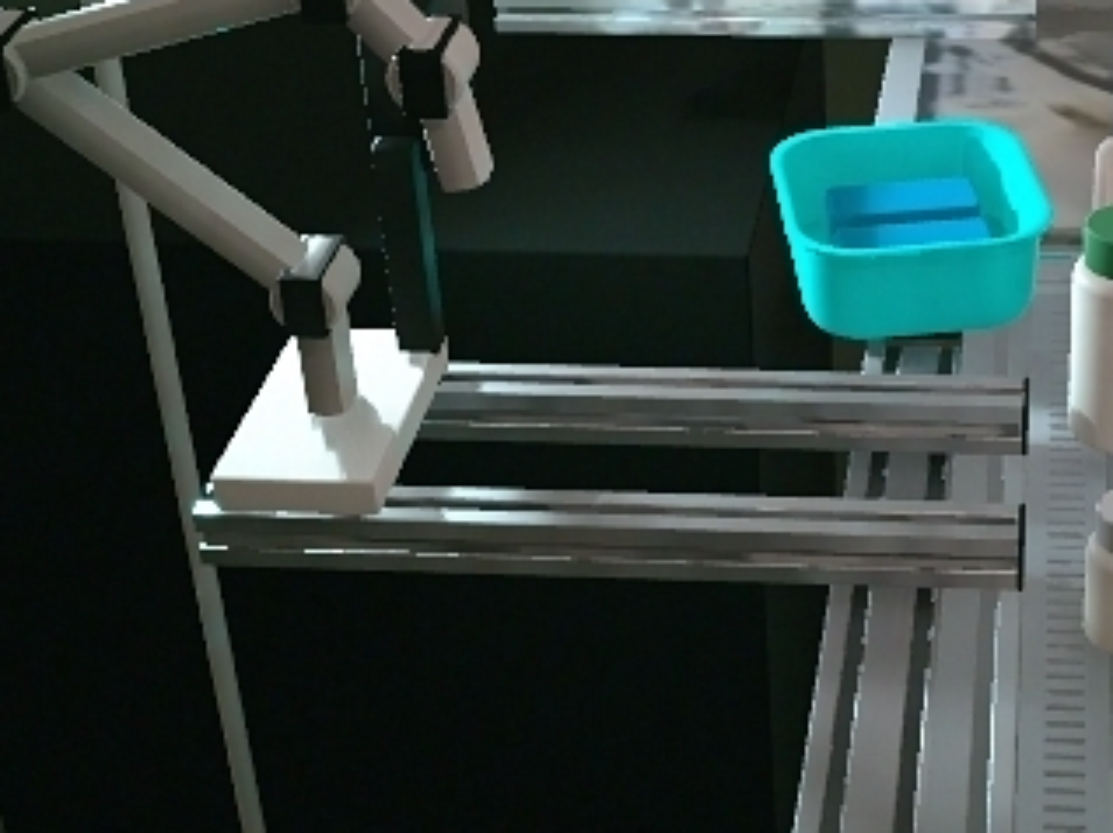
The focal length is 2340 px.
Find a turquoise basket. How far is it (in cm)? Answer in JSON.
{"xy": [838, 155], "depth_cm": 138.8}
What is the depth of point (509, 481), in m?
1.76
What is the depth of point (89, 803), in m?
1.96
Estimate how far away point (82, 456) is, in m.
1.78
